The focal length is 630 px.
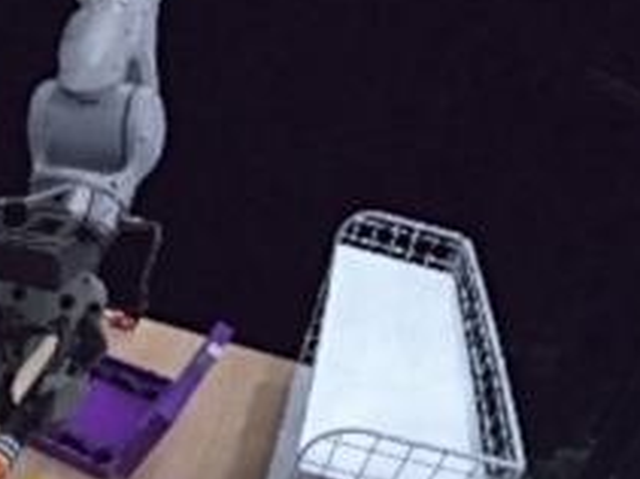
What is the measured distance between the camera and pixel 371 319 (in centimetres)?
64.2

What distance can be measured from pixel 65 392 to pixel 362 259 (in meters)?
0.436

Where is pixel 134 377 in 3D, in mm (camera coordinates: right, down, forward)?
(-226, 176, 754)

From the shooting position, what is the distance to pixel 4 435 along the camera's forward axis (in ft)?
1.240

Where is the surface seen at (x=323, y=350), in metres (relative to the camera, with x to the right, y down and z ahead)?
(0.005, 0.100, 0.571)

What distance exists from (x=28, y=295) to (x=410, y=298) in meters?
0.423

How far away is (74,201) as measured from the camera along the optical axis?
1.411 feet

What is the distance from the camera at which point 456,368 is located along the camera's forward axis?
0.600 m

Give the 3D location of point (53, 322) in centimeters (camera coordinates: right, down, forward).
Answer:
(-18.6, 6.1, 41.3)

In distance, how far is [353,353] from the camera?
57.9 cm

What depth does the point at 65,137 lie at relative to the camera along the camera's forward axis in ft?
1.508

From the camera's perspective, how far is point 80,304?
0.420 m

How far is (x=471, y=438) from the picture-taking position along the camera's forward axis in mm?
510

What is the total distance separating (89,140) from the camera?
1.512ft

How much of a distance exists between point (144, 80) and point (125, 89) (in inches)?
2.80
